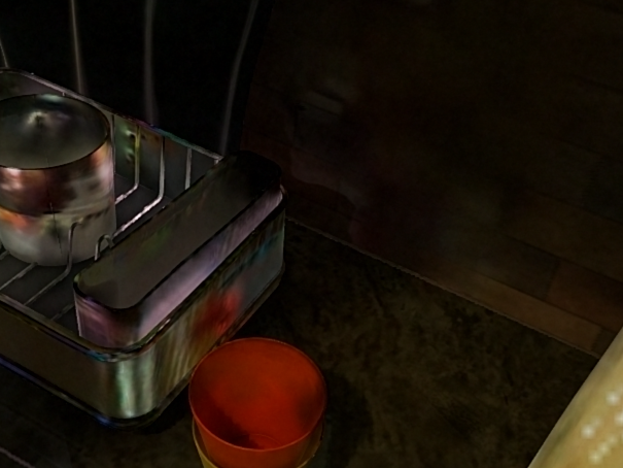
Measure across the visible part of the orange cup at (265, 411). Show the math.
Real size ~ 8.6 cm
Opposite edges: (191, 375), (312, 435)
Size in the image = sqrt((312 - 191)**2 + (435 - 375)**2) = 135 px
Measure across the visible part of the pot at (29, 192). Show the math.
Real size ~ 14.3 cm
Opposite edges: (35, 93), (46, 265)
Size in the image = sqrt((46 - 35)**2 + (265 - 93)**2) = 172 px
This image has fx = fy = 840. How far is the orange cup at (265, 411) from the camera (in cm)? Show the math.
Depth = focal length * real size / size in the image = 840 * 8.6 / 135 = 53.5 cm
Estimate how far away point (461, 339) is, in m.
0.717
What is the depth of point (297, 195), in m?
0.793
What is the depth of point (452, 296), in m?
0.754
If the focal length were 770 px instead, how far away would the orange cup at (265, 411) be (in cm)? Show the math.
Depth = focal length * real size / size in the image = 770 * 8.6 / 135 = 49.1 cm
